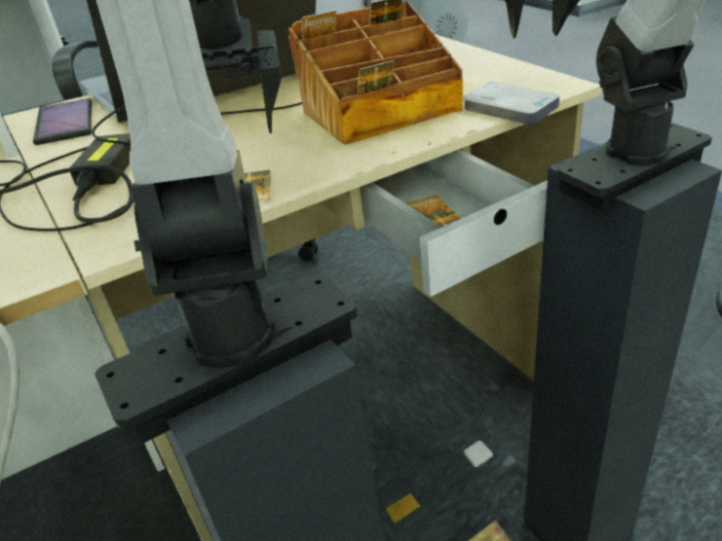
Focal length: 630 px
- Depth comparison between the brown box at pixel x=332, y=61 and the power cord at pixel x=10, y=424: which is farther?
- the brown box
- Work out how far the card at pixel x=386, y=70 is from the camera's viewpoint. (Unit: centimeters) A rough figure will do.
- 85 cm
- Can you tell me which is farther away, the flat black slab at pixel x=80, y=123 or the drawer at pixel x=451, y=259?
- the flat black slab
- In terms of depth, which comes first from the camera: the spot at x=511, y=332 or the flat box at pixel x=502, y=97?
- the flat box at pixel x=502, y=97
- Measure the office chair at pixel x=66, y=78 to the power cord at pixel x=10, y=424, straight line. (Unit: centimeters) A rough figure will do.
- 109 cm
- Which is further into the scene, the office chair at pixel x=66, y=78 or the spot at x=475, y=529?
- the office chair at pixel x=66, y=78
